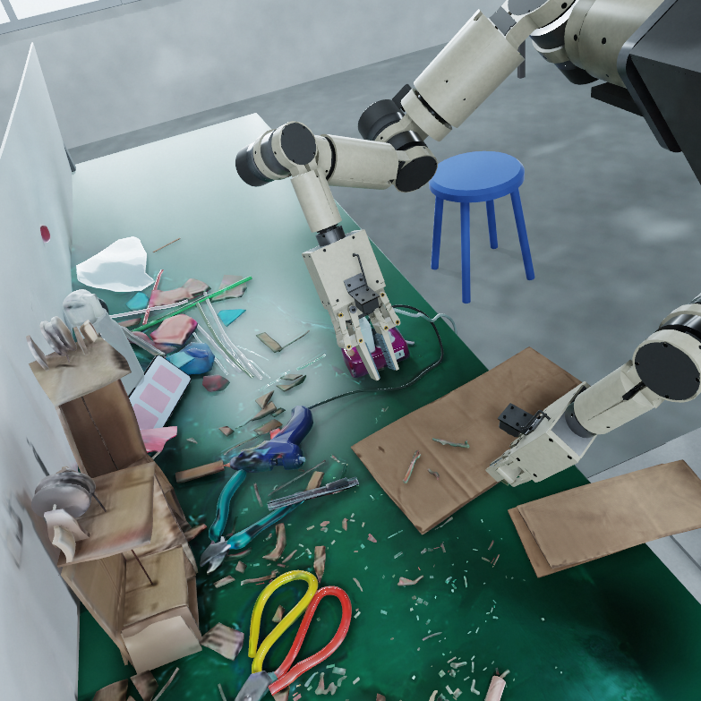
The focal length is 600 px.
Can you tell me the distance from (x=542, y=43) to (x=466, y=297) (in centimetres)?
140.9

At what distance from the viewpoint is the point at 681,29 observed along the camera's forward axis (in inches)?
22.07

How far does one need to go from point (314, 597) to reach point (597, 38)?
770mm

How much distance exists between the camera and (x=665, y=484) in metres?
0.76

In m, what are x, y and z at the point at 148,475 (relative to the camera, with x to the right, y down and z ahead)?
(-0.213, 0.131, 0.645)

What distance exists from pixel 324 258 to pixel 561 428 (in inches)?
13.91

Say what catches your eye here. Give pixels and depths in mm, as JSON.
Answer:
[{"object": "tall cardboard shelf model", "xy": [100, 371], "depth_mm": 648}, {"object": "stool", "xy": [454, 181], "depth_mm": 2044}, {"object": "white crumpled sheet", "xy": [117, 273], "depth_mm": 1420}, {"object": "plain brown cardboard strip", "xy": [594, 507], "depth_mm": 750}, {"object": "cardboard holder model", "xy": [113, 516], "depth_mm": 605}]

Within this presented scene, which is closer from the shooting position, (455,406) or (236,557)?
(236,557)

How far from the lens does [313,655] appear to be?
683 mm

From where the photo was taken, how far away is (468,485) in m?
0.82

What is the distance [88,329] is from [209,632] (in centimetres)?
38.1

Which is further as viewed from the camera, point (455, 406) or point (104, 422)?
point (455, 406)

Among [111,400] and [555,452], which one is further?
[111,400]

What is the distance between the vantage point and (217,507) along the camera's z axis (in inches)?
33.61

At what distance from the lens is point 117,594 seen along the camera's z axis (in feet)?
2.25

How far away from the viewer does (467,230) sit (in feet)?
6.81

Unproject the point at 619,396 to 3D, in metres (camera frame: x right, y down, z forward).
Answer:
(0.230, 0.038, 0.511)

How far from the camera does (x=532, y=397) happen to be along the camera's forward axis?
35.82 inches
